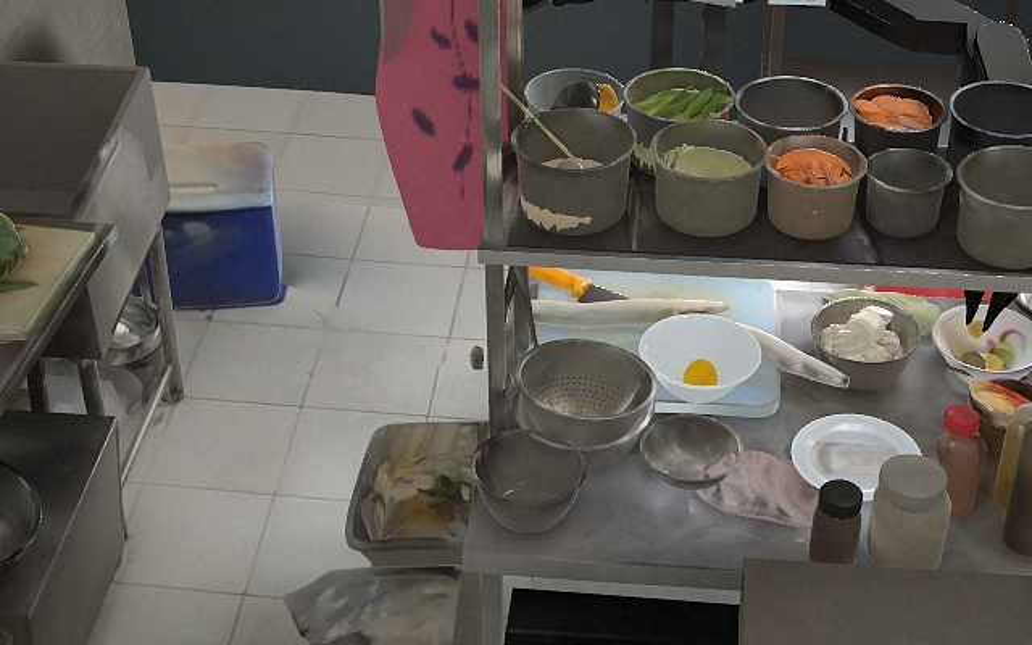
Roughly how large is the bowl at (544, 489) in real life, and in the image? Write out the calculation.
Physical size ≈ 16.2 cm
Edges: (483, 500), (580, 452)
Size in the image = √((580 − 483)² + (500 − 452)²) = 108 px
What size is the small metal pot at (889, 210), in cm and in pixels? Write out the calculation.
Physical size ≈ 10.0 cm
Edges: (867, 192), (943, 192)
Size in the image = 943 − 867 = 76 px
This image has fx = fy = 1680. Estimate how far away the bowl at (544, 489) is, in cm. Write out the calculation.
Distance = focal length × physical size ÷ size in the image = 1680 × 16.2 ÷ 108 = 252.0 cm
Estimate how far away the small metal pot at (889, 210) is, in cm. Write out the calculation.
Distance = focal length × physical size ÷ size in the image = 1680 × 10.0 ÷ 76 = 221.1 cm
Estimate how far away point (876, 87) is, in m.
2.446
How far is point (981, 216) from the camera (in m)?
2.211
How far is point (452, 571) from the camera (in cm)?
286.7
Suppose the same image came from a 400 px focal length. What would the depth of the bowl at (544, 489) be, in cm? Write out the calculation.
Distance = focal length × physical size ÷ size in the image = 400 × 16.2 ÷ 108 = 60.0 cm
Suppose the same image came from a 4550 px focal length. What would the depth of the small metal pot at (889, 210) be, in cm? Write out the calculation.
Distance = focal length × physical size ÷ size in the image = 4550 × 10.0 ÷ 76 = 598.7 cm
